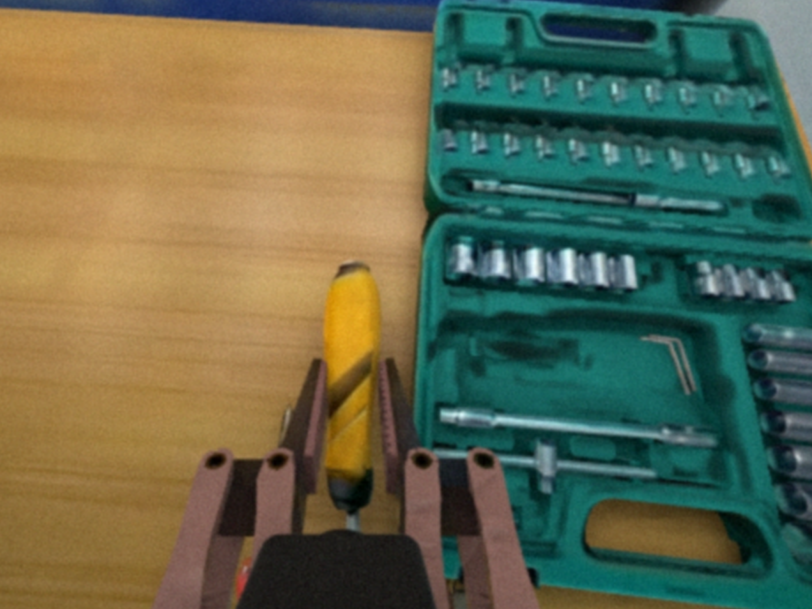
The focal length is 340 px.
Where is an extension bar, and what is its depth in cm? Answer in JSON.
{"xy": [558, 423], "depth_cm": 17.6}
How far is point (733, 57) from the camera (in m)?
0.26
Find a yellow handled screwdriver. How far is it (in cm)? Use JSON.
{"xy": [356, 365], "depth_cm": 15.3}
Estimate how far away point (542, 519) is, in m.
0.17
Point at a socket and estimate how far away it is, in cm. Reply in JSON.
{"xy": [565, 275], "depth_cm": 19.7}
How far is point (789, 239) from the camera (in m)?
0.21
